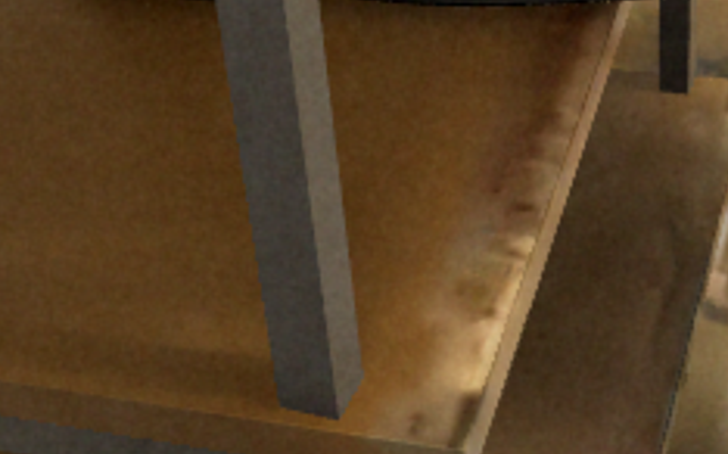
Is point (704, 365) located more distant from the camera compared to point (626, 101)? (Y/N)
Y
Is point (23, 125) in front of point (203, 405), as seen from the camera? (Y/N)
N
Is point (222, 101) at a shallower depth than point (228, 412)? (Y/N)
N
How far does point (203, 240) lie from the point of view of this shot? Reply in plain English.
Roughly 54 cm.
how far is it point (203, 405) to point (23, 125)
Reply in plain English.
About 17 cm, straight-line.
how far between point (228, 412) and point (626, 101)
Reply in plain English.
approx 60 cm
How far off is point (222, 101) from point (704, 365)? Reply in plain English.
Roughly 66 cm.
